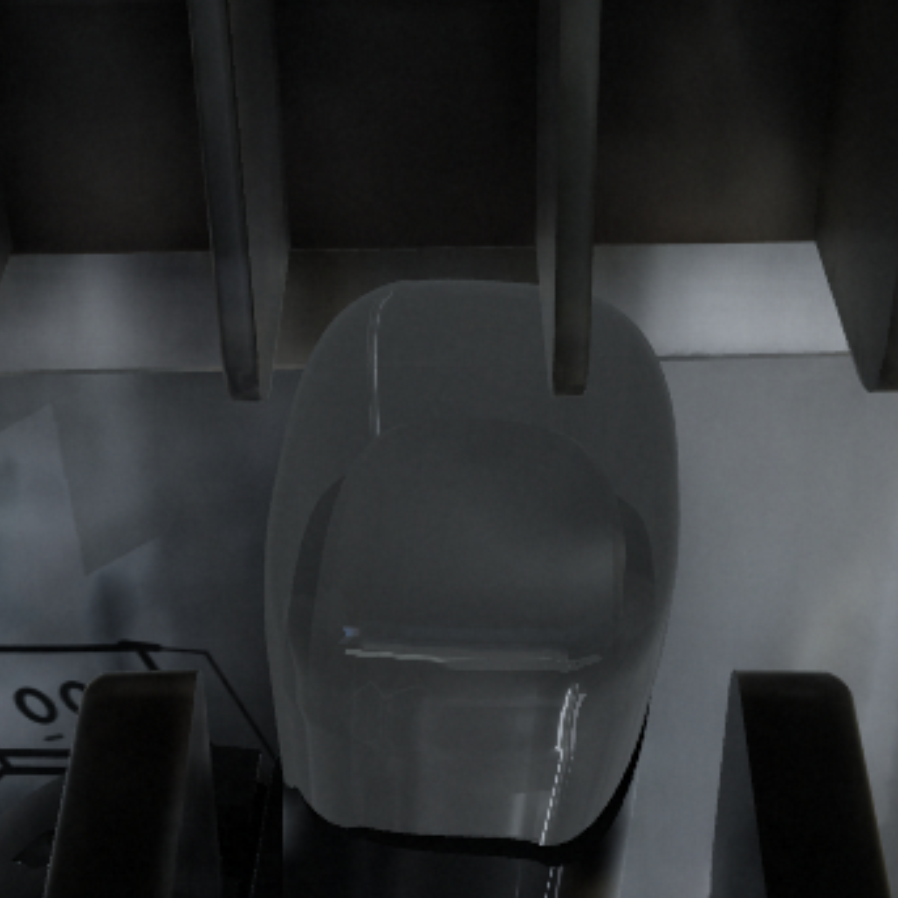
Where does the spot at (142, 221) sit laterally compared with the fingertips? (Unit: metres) 0.019 meters to the left
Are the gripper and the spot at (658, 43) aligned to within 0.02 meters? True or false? False
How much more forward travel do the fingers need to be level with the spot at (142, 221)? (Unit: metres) Approximately 0.010 meters
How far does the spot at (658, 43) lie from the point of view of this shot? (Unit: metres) Approximately 0.112 meters
